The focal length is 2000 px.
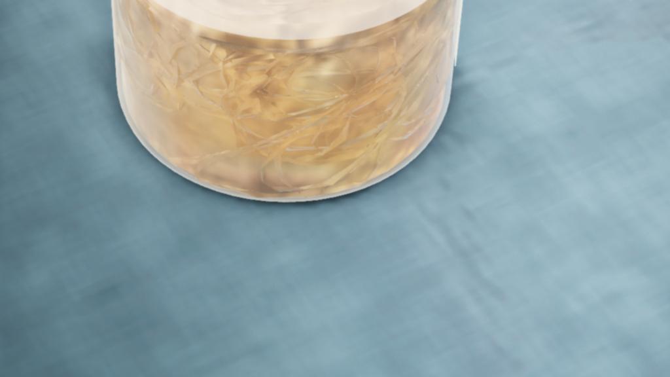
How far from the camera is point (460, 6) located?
472mm

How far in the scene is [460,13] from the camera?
469mm
